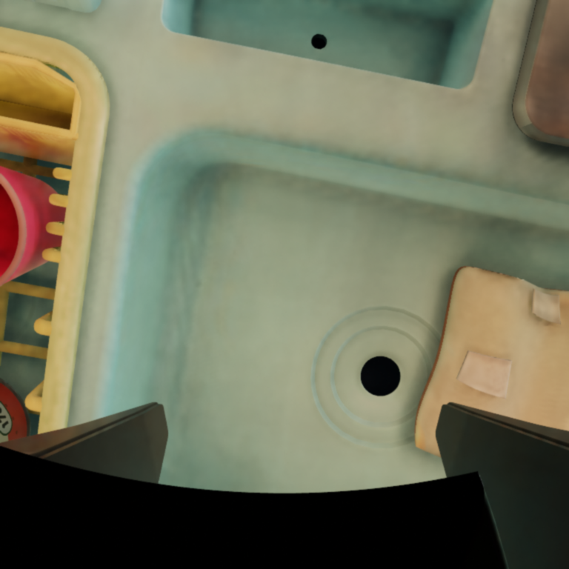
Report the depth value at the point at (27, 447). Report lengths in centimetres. 7.6 cm.
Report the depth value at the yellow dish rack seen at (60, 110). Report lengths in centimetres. 19.4 cm.
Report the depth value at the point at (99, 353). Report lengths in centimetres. 17.5 cm.
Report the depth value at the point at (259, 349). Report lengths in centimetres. 23.6 cm.
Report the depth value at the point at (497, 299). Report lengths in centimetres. 21.5 cm.
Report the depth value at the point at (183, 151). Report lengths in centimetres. 18.3 cm.
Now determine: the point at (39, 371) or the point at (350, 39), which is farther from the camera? The point at (39, 371).
